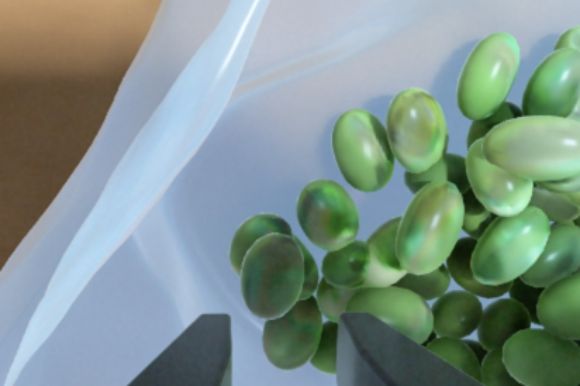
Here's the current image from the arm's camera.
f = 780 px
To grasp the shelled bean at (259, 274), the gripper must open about 1 cm.
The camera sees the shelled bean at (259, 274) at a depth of 12 cm.
